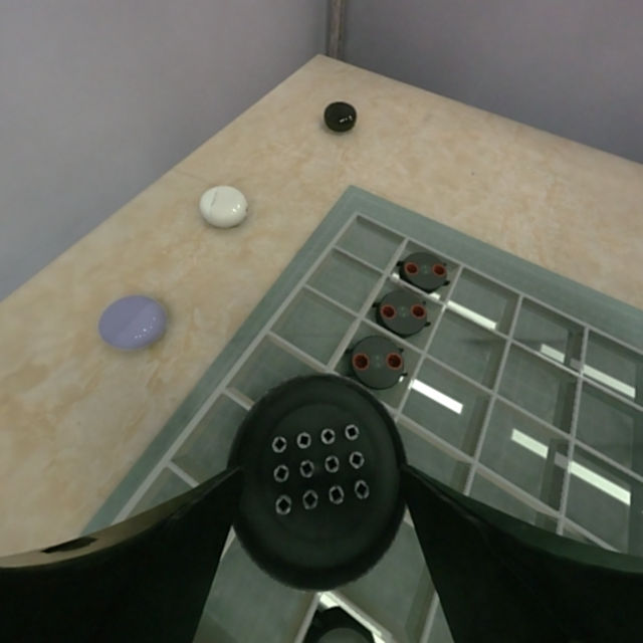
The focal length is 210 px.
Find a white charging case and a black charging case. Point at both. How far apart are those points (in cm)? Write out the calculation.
White charging case: pixel (229, 206), depth: about 22.7 cm
Black charging case: pixel (334, 112), depth: about 29.9 cm
Gap in the image plane: about 20.8 cm
Depth gap = 29.9 - 22.7 = 7.2 cm
Distance = sqrt(gap in the image plane^2 + depth gap^2) = sqrt(20.8^2 + 7.2^2) = 22.0 cm
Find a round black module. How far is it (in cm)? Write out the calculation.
Pixel: (368, 370)
Edges: (370, 335), (379, 390)
Apparent size = sqrt((379 - 370)^2 + (390 - 335)^2) = 56 px
Real size: about 4.5 cm
Depth = focal length * real size / apparent size = 210 * 4.5 / 56 = 16.9 cm
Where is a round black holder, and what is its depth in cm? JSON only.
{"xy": [346, 528], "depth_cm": 12.0}
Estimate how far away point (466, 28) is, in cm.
34.3
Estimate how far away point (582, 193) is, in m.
0.293
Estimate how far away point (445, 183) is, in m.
0.287
